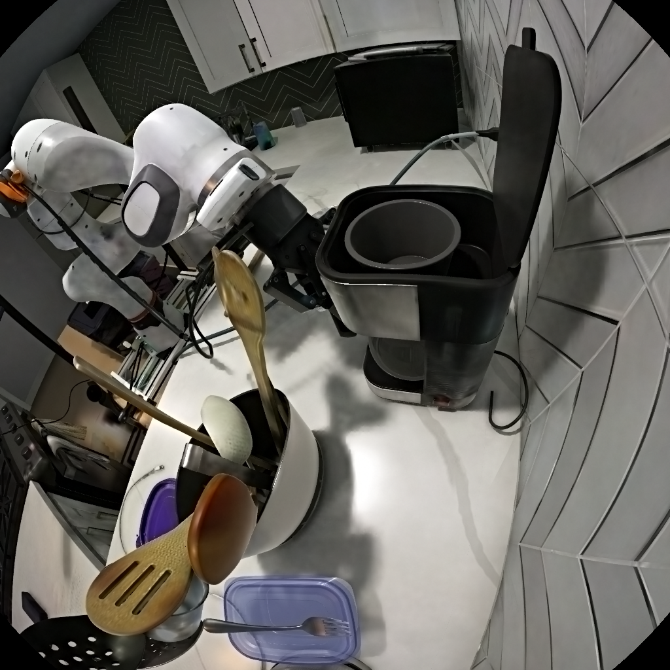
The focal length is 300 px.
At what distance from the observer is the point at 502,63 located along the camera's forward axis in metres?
0.304

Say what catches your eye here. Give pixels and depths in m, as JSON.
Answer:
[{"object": "off-white utensil", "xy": [232, 424], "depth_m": 0.259}, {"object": "black rectangular appliance", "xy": [423, 95], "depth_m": 0.665}, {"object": "round grey container", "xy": [387, 227], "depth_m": 0.296}, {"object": "slotted wooden utensil", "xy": [168, 553], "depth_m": 0.145}, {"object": "reddish-brown wooden spoon", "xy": [222, 547], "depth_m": 0.147}, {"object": "wooden spatula", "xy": [137, 402], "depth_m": 0.202}]

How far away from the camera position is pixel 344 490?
36.4 centimetres

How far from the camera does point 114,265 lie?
59.2 cm

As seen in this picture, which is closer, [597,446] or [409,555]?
[597,446]

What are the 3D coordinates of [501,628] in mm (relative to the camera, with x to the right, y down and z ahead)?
(178, 313, 172)

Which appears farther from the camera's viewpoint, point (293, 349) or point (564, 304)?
point (293, 349)

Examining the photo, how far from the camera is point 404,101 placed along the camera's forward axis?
69.9 centimetres

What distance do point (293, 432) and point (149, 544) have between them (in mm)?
173

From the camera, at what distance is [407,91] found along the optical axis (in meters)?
0.667

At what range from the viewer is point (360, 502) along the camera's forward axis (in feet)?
1.148

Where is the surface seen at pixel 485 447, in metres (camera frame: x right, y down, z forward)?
(0.201, 0.150, 0.345)

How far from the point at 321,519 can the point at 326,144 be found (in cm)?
123.9

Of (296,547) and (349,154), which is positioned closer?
(296,547)

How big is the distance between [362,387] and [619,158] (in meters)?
0.415

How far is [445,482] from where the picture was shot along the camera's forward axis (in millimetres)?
336

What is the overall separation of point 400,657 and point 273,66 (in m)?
1.687

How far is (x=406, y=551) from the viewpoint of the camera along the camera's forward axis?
0.298 meters
